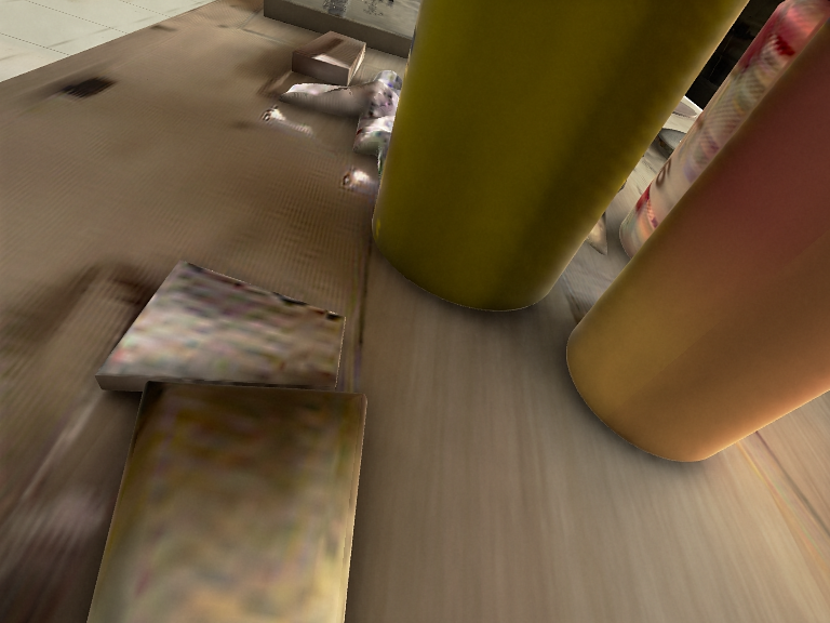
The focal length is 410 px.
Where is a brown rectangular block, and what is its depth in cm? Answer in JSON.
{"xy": [335, 52], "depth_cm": 31.2}
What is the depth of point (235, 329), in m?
0.12
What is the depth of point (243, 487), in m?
0.08
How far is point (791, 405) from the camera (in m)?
0.12
